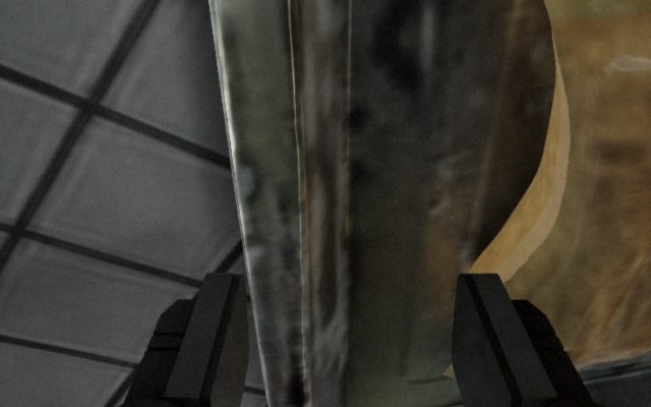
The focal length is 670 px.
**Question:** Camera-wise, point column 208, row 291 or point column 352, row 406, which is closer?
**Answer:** That's point column 208, row 291.

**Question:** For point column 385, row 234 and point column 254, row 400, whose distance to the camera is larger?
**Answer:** My answer is point column 254, row 400.

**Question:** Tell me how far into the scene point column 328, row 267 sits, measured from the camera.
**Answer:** Maybe 160 millimeters.

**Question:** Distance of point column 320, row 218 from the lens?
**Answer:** 145 millimeters or so.

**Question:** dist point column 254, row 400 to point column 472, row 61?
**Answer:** My estimate is 132 millimeters.

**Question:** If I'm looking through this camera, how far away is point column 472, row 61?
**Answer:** About 134 millimeters from the camera.

